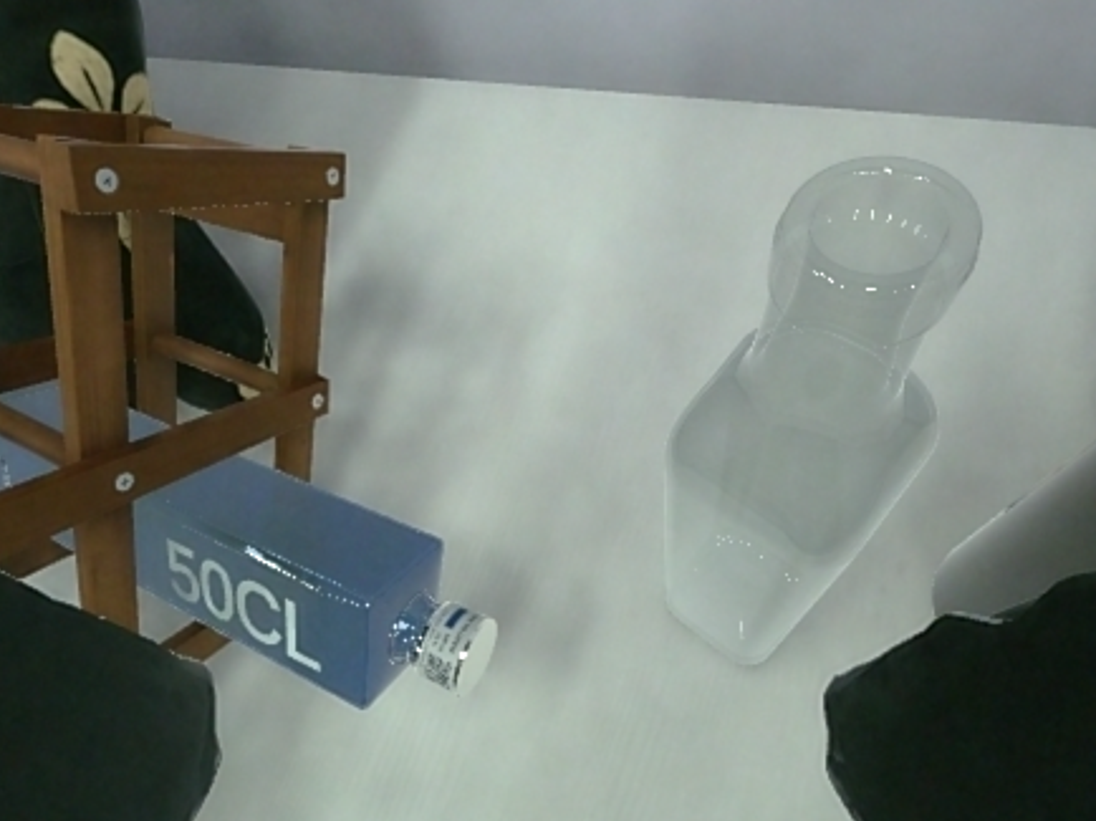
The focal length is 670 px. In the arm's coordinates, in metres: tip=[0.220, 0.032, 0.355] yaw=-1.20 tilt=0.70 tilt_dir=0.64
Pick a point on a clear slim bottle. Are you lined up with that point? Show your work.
Clear slim bottle: pixel (738, 531)
Spot straight below the gripper: (634, 738)
Offset right in the picture ≈ 0.038 m
Offset up in the picture ≈ 0.043 m
Picture right, in the arm's axes = (cos(yaw), sin(yaw)) = (cos(-1.20), sin(-1.20)) = (0.362, -0.932)
Picture up, in the arm's axes = (-sin(yaw), cos(yaw)) = (0.932, 0.362)
Move = offset right * picture right + offset up * picture up = 0.038 * (0.362, -0.932) + 0.043 * (0.932, 0.362) = (0.054, -0.020) m
Goal = tip + move = (0.220, 0.032) + (0.054, -0.020) = (0.274, 0.012) m
Distance to move = sqrt(0.054^2 + (-0.020)^2) = 0.058 m
Lined up (within 0.02 m)? 0.058 >= 0.02, so no
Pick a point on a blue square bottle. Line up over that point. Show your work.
Blue square bottle: pixel (349, 559)
Spot straight below the gripper: (634, 738)
Offset right in the picture ≈ -0.106 m
Offset up in the picture ≈ 0.066 m
Picture right, in the arm's axes = (cos(yaw), sin(yaw)) = (cos(-1.20), sin(-1.20)) = (0.362, -0.932)
Picture up, in the arm's axes = (-sin(yaw), cos(yaw)) = (0.932, 0.362)
Move = offset right * picture right + offset up * picture up = -0.106 * (0.362, -0.932) + 0.066 * (0.932, 0.362) = (0.023, 0.123) m
Goal = tip + move = (0.220, 0.032) + (0.023, 0.123) = (0.243, 0.155) m
Distance to move = sqrt(0.023^2 + 0.123^2) = 0.125 m
Lined up before the move (within 0.02 m)? 0.125 >= 0.02, so no
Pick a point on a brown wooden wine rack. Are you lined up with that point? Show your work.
Brown wooden wine rack: pixel (102, 155)
Spot straight below the gripper: (634, 738)
Offset right in the picture ≈ -0.137 m
Offset up in the picture ≈ 0.157 m
Picture right, in the arm's axes = (cos(yaw), sin(yaw)) = (cos(-1.20), sin(-1.20)) = (0.362, -0.932)
Picture up, in the arm's axes = (-sin(yaw), cos(yaw)) = (0.932, 0.362)
Move = offset right * picture right + offset up * picture up = -0.137 * (0.362, -0.932) + 0.157 * (0.932, 0.362) = (0.097, 0.185) m
Goal = tip + move = (0.220, 0.032) + (0.097, 0.185) = (0.317, 0.217) m
Distance to move = sqrt(0.097^2 + 0.185^2) = 0.209 m
Lined up (within 0.02 m)? 0.209 >= 0.02, so no
